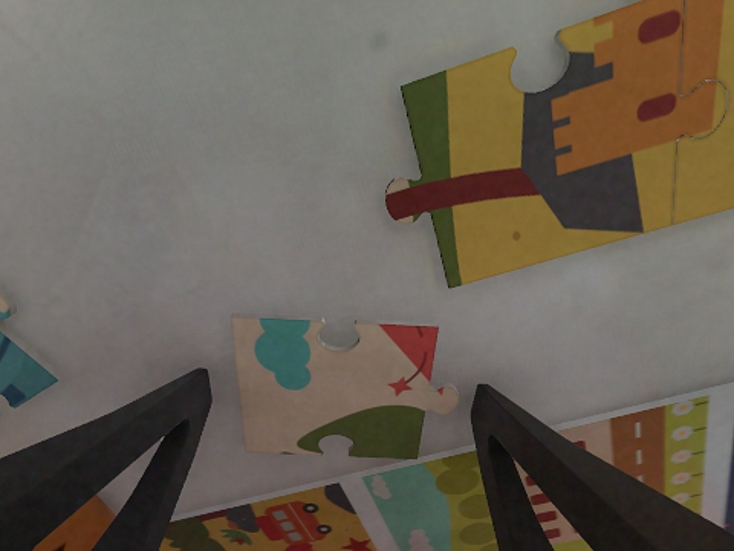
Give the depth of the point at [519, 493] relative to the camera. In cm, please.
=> 9.2 centimetres
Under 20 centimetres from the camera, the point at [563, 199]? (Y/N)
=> Y
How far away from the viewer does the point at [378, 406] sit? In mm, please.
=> 112 millimetres
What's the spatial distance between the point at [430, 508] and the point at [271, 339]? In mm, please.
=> 93 millimetres
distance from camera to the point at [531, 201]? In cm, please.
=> 8.6 centimetres
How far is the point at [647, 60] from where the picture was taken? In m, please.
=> 0.074 metres
